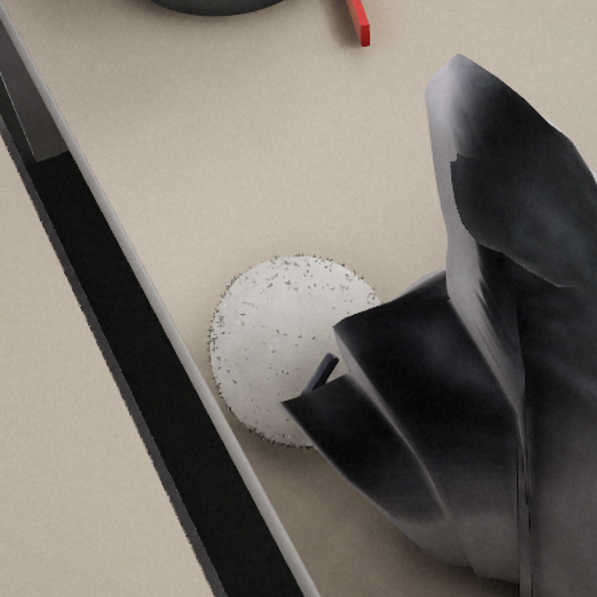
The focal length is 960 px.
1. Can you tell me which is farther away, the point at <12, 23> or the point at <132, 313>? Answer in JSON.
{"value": "point at <132, 313>"}
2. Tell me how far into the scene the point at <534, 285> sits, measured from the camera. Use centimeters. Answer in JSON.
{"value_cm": 8.9}
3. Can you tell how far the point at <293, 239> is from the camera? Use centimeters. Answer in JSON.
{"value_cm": 23.8}
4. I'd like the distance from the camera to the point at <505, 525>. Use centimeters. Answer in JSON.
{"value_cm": 15.3}
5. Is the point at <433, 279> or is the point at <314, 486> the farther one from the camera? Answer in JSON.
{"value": "point at <314, 486>"}
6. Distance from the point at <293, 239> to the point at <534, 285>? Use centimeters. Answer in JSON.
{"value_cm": 15.1}
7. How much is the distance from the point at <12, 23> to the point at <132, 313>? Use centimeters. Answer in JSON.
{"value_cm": 89.9}
